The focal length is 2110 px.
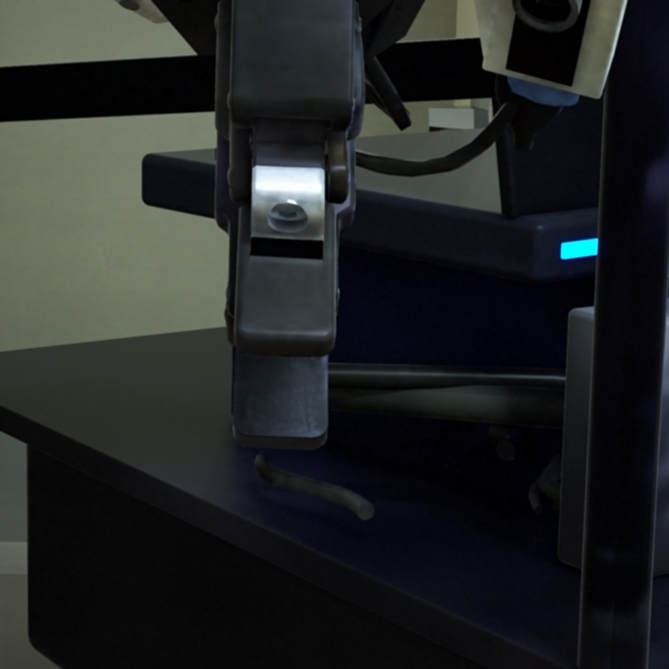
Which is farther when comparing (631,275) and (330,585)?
(330,585)

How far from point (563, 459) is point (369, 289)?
0.19 meters

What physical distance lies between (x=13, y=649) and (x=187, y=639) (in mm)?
841

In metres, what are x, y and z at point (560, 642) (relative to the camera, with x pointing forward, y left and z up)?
(0.817, -0.087, -0.119)

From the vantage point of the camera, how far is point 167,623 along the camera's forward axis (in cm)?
114.2

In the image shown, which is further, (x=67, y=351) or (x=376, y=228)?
(x=67, y=351)

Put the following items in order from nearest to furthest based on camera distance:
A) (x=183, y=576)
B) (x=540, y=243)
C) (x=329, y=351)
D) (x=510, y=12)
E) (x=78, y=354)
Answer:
1. (x=329, y=351)
2. (x=510, y=12)
3. (x=540, y=243)
4. (x=183, y=576)
5. (x=78, y=354)

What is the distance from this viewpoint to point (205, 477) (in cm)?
104.1

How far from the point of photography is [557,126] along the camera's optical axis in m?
0.92

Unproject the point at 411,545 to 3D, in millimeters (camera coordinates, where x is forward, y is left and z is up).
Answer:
(936, -34, -94)

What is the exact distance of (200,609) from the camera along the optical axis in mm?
1108

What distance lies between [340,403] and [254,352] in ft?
1.67

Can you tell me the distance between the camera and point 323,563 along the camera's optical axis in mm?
921

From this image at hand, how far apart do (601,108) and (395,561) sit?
220mm

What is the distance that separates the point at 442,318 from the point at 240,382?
1.751 ft

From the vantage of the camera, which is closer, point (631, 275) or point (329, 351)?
point (329, 351)

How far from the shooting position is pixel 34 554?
1.29 meters

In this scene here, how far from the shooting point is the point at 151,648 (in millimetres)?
1161

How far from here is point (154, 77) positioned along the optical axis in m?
0.81

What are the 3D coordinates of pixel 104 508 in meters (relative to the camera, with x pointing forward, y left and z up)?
(1.197, 0.131, -0.099)

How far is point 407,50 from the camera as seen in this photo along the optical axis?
77.1cm

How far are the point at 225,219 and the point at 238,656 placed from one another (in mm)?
589

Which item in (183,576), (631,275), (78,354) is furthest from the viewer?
(78,354)
